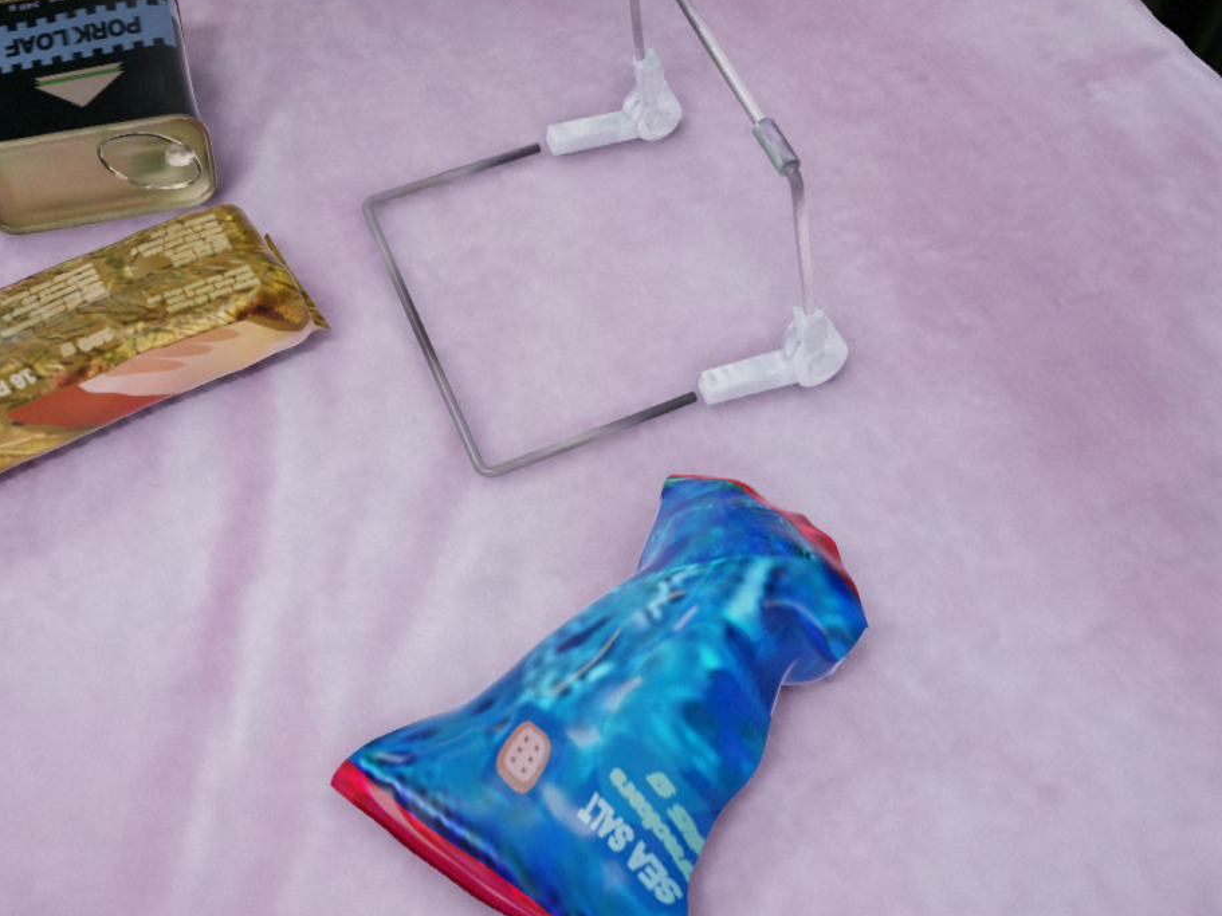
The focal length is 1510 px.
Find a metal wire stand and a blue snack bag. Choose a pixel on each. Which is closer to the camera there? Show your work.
Metal wire stand: pixel (814, 364), depth ≈ 59.2 cm
Blue snack bag: pixel (621, 742), depth ≈ 46.4 cm
Depths: 46.4 < 59.2
Closer to the camera: blue snack bag
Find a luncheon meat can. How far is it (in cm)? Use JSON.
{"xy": [75, 146], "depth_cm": 60.1}
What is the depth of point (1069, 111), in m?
0.703
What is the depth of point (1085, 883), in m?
0.499
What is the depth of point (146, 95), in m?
0.610
